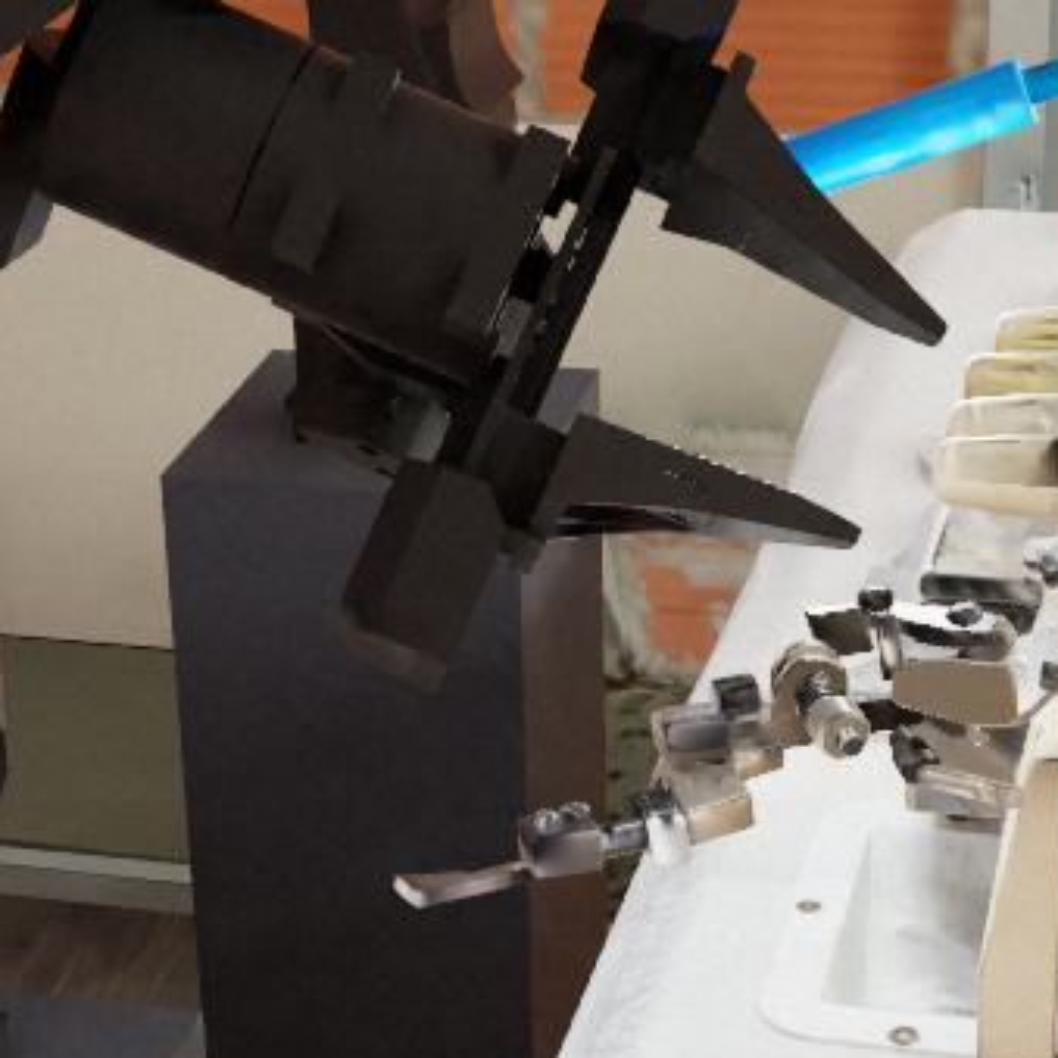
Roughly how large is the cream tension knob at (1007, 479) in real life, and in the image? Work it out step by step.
True size ~ 2.8 cm
Edges: (933, 479), (1057, 479)
Size in pixels = 1057 - 933 = 124 px
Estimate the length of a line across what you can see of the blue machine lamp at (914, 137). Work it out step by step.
True size ~ 1.7 cm
Edges: (901, 100), (922, 161)
Size in pixels = sqrt((922 - 901)**2 + (161 - 100)**2) = 65 px
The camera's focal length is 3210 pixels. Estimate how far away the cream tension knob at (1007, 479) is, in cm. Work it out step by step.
Distance from the camera = focal length * true size / size in pixels = 3210 * 2.8 / 124 = 72.5 cm
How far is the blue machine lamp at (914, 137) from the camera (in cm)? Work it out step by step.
Distance from the camera = focal length * true size / size in pixels = 3210 * 1.7 / 65 = 84.0 cm
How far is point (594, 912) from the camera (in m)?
1.386
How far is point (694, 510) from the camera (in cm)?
70.6
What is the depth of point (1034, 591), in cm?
87.4
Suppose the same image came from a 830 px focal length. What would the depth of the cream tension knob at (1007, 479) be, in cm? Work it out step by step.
Distance from the camera = focal length * true size / size in pixels = 830 * 2.8 / 124 = 18.7 cm
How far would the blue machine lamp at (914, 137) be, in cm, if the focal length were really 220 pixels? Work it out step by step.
Distance from the camera = focal length * true size / size in pixels = 220 * 1.7 / 65 = 5.8 cm
